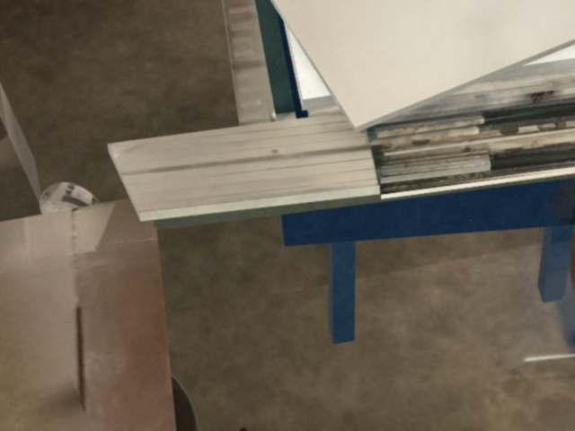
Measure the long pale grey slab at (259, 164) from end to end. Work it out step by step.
True size: about 49.8 cm
Endpoints: (122, 180), (371, 152)
Size in the image = sqrt((371 - 122)^2 + (180 - 152)^2) = 251 px
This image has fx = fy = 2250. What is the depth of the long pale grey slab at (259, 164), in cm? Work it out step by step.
Depth = focal length * true size / size in the image = 2250 * 49.8 / 251 = 446.4 cm
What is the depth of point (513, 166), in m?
4.494
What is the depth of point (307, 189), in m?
4.415
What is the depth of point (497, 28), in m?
4.616
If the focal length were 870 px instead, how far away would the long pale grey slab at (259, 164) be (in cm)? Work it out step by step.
Depth = focal length * true size / size in the image = 870 * 49.8 / 251 = 172.6 cm
